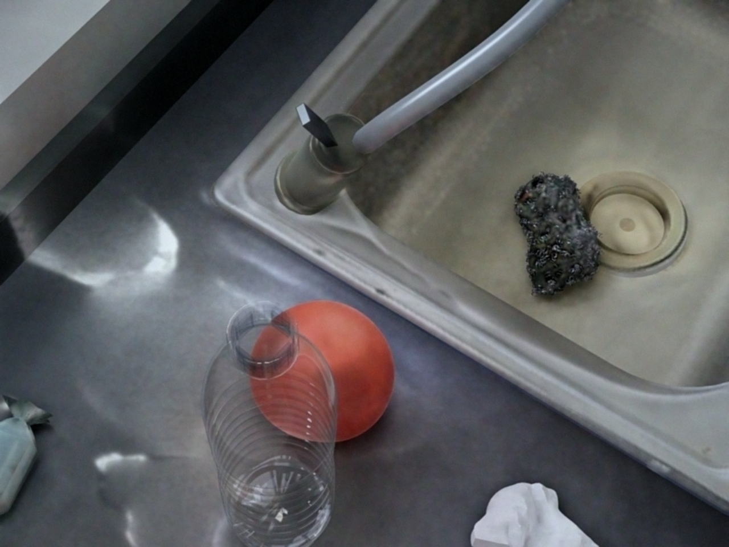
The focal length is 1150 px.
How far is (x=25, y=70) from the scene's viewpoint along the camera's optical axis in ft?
2.13

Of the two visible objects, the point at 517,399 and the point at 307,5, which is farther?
the point at 307,5

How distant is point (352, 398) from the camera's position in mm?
619

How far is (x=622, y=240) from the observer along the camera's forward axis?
930mm

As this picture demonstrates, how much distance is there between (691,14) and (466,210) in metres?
0.29

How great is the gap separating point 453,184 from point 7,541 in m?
0.47

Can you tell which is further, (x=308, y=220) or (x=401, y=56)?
(x=401, y=56)

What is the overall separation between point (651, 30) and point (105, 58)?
54.1cm

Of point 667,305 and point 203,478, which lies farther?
point 667,305

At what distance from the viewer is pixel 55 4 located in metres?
0.68

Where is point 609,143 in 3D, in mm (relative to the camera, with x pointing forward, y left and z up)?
(977, -208, 110)

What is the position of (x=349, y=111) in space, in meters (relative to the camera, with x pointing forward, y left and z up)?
(0.787, 0.010, 0.111)

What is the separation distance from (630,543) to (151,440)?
0.916ft

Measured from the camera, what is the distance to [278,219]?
73.2cm

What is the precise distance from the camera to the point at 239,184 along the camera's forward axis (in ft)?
2.44

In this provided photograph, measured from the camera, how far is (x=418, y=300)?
0.71 m

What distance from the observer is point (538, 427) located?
2.216 feet
